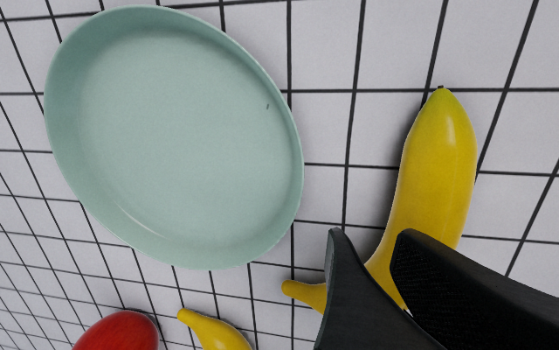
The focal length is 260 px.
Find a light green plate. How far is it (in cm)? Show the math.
Pixel: (148, 94)
Opposite edges: (69, 32), (278, 242)
Apparent span = √((278 - 69)² + (242 - 32)²) = 296 px
True span ≈ 18.7 cm
Distance = focal length × true span / apparent span = 260 × 18.7 / 296 = 16.4 cm
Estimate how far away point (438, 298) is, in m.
0.085
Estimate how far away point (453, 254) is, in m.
0.089
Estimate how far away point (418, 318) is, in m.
0.095
